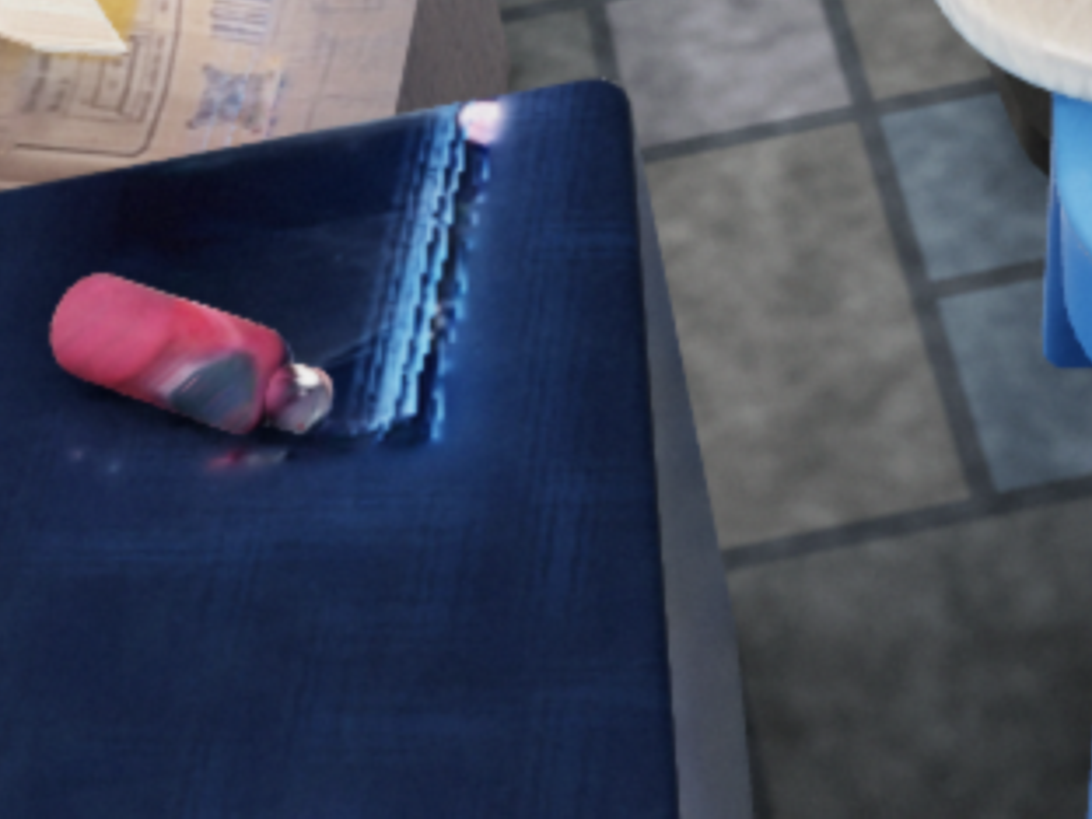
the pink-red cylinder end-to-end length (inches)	3.2
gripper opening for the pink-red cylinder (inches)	1.2
